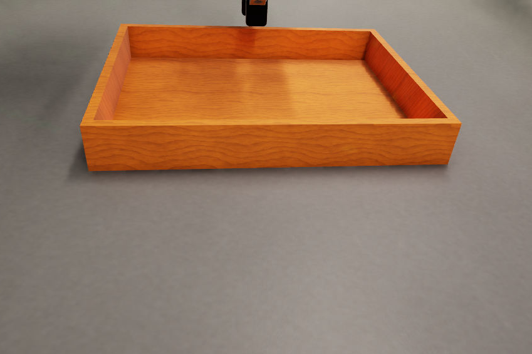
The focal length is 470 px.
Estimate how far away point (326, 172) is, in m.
0.370
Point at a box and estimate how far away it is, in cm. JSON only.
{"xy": [150, 83], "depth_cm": 47.3}
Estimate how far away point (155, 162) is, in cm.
35.4
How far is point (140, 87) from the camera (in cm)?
46.4
